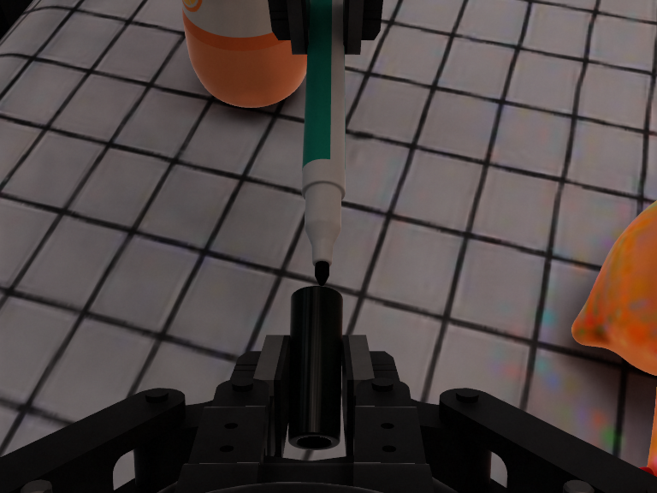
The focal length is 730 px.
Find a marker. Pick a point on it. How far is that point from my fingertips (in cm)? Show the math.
Where the fingertips would meet: at (315, 376), depth ≈ 20.4 cm
Marker: at (320, 67), depth ≈ 25.9 cm
Ahead = object depth - fingertip depth = 25.9 - 20.4 = 5.5 cm
Right of the fingertips ≈ 0.1 cm
Down from the fingertips ≈ -10.0 cm
Straight-line distance = √(ahead² + right² + down²) = √(5.5² + 0.1² + (-10.0)²) = 11.4 cm
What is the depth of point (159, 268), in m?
0.336
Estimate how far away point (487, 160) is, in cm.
37.4
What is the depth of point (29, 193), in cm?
36.3
